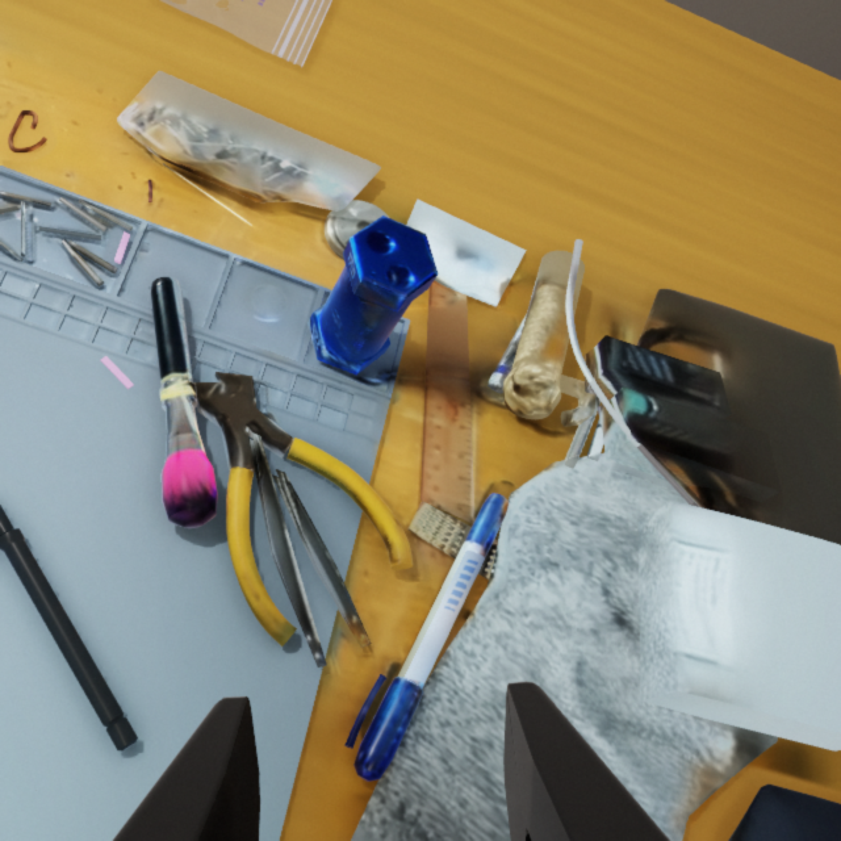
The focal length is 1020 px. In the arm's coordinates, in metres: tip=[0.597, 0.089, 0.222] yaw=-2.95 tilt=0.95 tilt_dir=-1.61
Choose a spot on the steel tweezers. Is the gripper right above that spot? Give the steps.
Steel tweezers: at (306, 620)
Where the gripper would land: (127, 837)
Error right in the picture ≈ 0.069 m
Error up in the picture ≈ 0.083 m
Picture right, in the arm's axes = (cos(yaw), sin(yaw)) = (cos(-2.95), sin(-2.95)) = (-0.982, -0.190)
Picture up, in the arm's axes = (-sin(yaw), cos(yaw)) = (0.190, -0.982)
Move = error right × picture right + error up × picture up = 0.069 × (-0.982, -0.190) + 0.083 × (0.190, -0.982) = (-0.052, -0.095) m
Goal = tip + move = (0.597, 0.089) + (-0.052, -0.095) = (0.545, -0.006) m
Distance to move = √((-0.052)² + (-0.095)²) = 0.108 m
Lined up (within 0.02 m)? 0.108 ≥ 0.02, so no
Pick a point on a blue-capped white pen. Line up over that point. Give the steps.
Blue-capped white pen: at (396, 708)
Where the gripper would land: (127, 837)
Error right in the picture ≈ 0.105 m
Error up in the picture ≈ 0.045 m
Picture right, in the arm's axes = (cos(yaw), sin(yaw)) = (cos(-2.95), sin(-2.95)) = (-0.982, -0.190)
Picture up, in the arm's axes = (-sin(yaw), cos(yaw)) = (0.190, -0.982)
Move = error right × picture right + error up × picture up = 0.105 × (-0.982, -0.190) + 0.045 × (0.190, -0.982) = (-0.095, -0.064) m
Goal = tip + move = (0.597, 0.089) + (-0.095, -0.064) = (0.502, 0.025) m
Distance to move = √((-0.095)² + (-0.064)²) = 0.115 m
Lined up to begin with (within 0.02 m)? 0.115 ≥ 0.02, so no
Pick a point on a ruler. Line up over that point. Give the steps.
Ruler: at (451, 436)
Where the gripper would land: (127, 837)
Error right in the picture ≈ 0.144 m
Error up in the picture ≈ 0.177 m
Picture right, in the arm's axes = (cos(yaw), sin(yaw)) = (cos(-2.95), sin(-2.95)) = (-0.982, -0.190)
Picture up, in the arm's axes = (-sin(yaw), cos(yaw)) = (0.190, -0.982)
Move = error right × picture right + error up × picture up = 0.144 × (-0.982, -0.190) + 0.177 × (0.190, -0.982) = (-0.108, -0.201) m
Goal = tip + move = (0.597, 0.089) + (-0.108, -0.201) = (0.489, -0.112) m
Distance to move = √((-0.108)² + (-0.201)²) = 0.228 m
Lined up to begin with (within 0.02 m)? 0.228 ≥ 0.02, so no
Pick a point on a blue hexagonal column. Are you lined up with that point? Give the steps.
Blue hexagonal column: at (381, 268)
Where the gripper would land: (127, 837)
Error right in the picture ≈ 0.085 m
Error up in the picture ≈ 0.217 m
Picture right, in the arm's axes = (cos(yaw), sin(yaw)) = (cos(-2.95), sin(-2.95)) = (-0.982, -0.190)
Picture up, in the arm's axes = (-sin(yaw), cos(yaw)) = (0.190, -0.982)
Move = error right × picture right + error up × picture up = 0.085 × (-0.982, -0.190) + 0.217 × (0.190, -0.982) = (-0.042, -0.229) m
Goal = tip + move = (0.597, 0.089) + (-0.042, -0.229) = (0.555, -0.140) m
Distance to move = √((-0.042)² + (-0.229)²) = 0.233 m
Lined up (within 0.02 m)? 0.233 ≥ 0.02, so no
